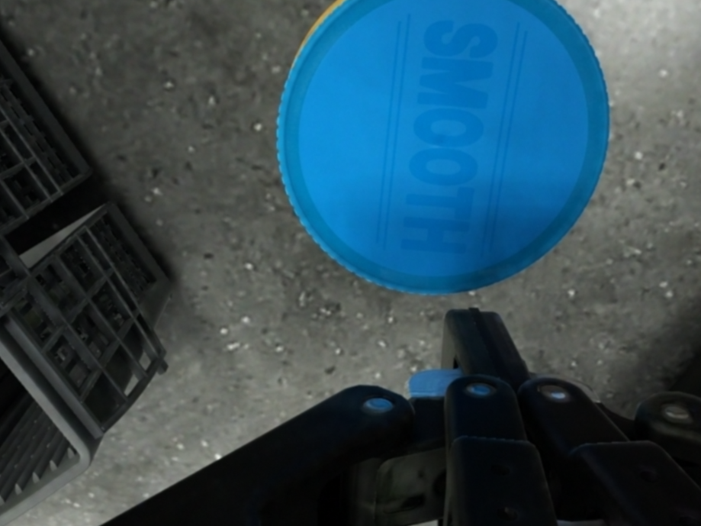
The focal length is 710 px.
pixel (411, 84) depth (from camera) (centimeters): 15.2
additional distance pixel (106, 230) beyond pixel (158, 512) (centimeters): 18.3
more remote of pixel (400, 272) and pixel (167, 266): pixel (167, 266)
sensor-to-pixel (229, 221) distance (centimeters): 29.6
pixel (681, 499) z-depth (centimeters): 9.0
